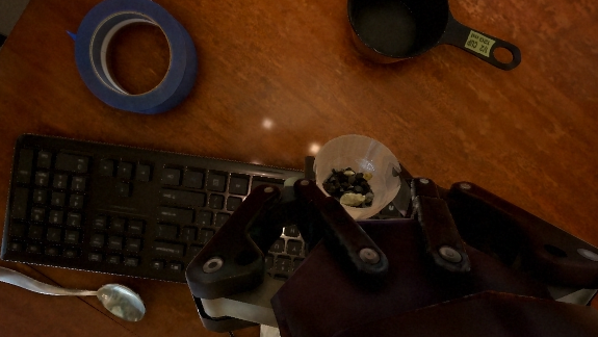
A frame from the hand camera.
<question>Could you work out the distance between the small translucent cup at 364,161 and the small black container at 394,20? Use cm. Return JSON.</question>
<answer>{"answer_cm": 17.9}</answer>
<question>Could you work out the distance between pixel 364,304 and the small stone at 357,198? Use cm. Return JSON.</question>
<answer>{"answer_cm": 9.7}</answer>
<question>Could you work out the distance between the silver spoon at 129,309 and the blue tape roll at 102,19? Use cm. Return JSON.</question>
<answer>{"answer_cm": 31.0}</answer>
<question>Could you work out the distance between pixel 405,161 and pixel 167,136? Use cm. Return JSON.</question>
<answer>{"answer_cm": 26.7}</answer>
<question>Could you work out the distance between pixel 216,55 and pixel 346,302? Use cm. Return JSON.</question>
<answer>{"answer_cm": 27.0}</answer>
<question>Could you work out the distance between pixel 262,227 and pixel 35,19? Use cm. Return JSON.</question>
<answer>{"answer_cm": 34.8}</answer>
<question>What distance separates the silver spoon at 129,309 from the camera? Use cm. Return JSON.</question>
<answer>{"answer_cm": 28.0}</answer>
<question>Farther one, pixel 167,136 or the small translucent cup at 364,161? Return JSON.</question>
<answer>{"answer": "pixel 167,136"}</answer>
